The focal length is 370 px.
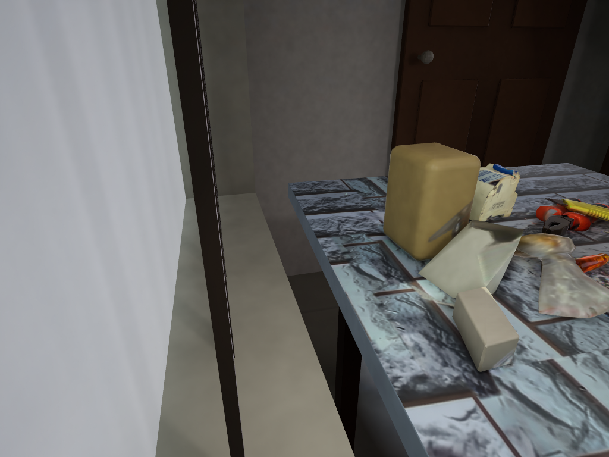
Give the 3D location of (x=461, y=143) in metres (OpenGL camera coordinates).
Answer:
(0.741, 0.399, -1.736)

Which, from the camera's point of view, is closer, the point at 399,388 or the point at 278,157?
the point at 399,388

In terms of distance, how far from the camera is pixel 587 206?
1.761ft

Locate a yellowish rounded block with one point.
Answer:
(418, 212)

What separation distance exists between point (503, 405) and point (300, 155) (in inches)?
56.33

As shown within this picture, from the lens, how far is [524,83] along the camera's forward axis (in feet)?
5.521

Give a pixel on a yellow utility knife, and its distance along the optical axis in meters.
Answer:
(577, 204), 0.537 meters

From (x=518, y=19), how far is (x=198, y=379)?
186.7 centimetres

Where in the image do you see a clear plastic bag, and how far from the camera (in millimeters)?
(555, 290), 386 millimeters

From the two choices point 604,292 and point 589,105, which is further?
point 589,105

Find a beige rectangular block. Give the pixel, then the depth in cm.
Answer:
(481, 338), 29.6 cm

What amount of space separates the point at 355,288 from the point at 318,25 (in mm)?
1320

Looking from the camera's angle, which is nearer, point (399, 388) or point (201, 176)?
point (201, 176)

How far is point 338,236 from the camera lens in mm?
526

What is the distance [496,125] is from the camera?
1.741 m

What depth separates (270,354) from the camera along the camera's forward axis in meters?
0.395

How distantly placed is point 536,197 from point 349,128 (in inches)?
41.65

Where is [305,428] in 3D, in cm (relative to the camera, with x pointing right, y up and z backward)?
(0.1, -17.2, -31.7)

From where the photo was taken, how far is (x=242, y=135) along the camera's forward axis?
791 mm

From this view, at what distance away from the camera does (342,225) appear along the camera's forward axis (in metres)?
0.561

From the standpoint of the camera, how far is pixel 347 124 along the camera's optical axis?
63.51 inches
